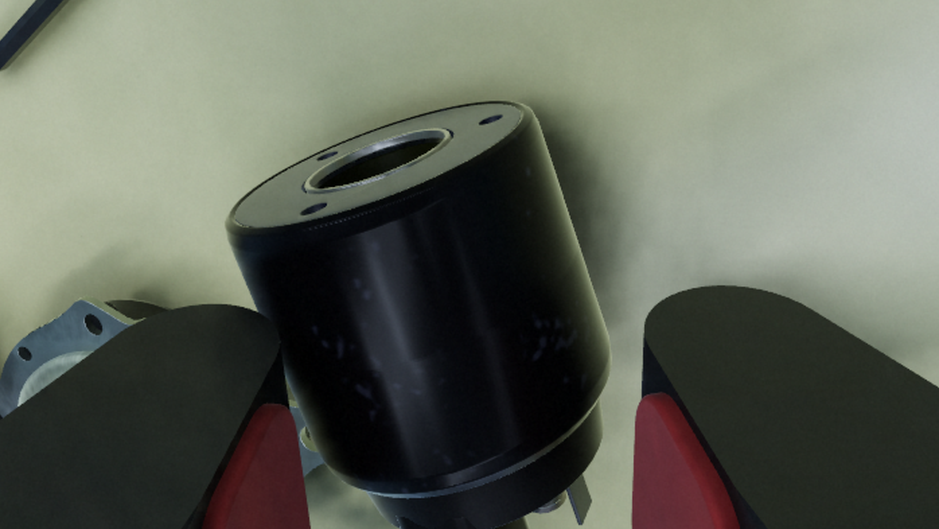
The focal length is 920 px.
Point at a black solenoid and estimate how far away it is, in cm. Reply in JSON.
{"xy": [484, 275], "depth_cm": 12.5}
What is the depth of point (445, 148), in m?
0.14
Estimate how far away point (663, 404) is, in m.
0.11
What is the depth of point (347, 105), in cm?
17.5
